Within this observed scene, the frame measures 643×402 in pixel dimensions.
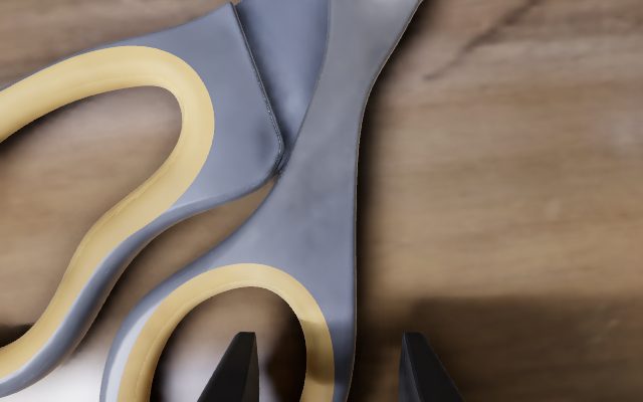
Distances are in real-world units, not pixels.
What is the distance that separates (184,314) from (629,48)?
93 millimetres

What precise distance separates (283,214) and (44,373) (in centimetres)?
4.9

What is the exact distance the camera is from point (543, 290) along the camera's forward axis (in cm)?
13.3

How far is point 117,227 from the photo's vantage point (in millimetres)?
120

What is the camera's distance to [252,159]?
0.12 metres

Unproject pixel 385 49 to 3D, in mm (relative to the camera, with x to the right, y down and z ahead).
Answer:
(11, -25, 122)

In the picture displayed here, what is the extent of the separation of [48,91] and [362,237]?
0.06 m

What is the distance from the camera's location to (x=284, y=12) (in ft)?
0.41

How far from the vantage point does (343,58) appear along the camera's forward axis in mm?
122

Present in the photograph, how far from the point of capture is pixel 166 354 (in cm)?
13.4

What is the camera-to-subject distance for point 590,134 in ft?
0.43

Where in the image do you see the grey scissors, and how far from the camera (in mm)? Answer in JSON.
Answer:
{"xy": [247, 130], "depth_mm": 120}

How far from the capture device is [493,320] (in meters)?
0.13

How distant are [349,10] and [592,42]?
0.152 ft

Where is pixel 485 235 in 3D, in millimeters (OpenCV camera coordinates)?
(30, 6, 133)
